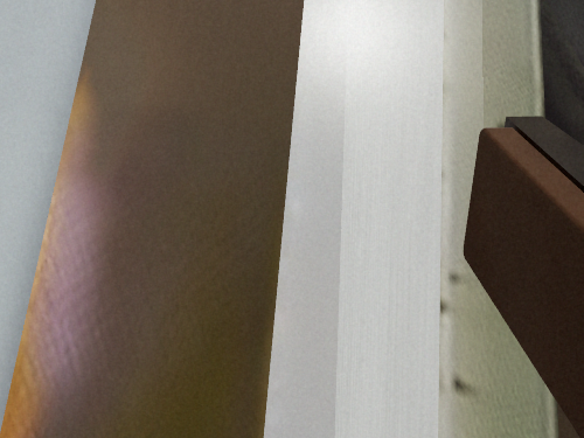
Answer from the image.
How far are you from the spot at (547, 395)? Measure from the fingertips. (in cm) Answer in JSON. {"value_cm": 9.5}
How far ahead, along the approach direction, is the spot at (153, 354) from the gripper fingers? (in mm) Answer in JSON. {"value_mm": 20}
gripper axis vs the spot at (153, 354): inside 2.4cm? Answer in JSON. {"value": false}
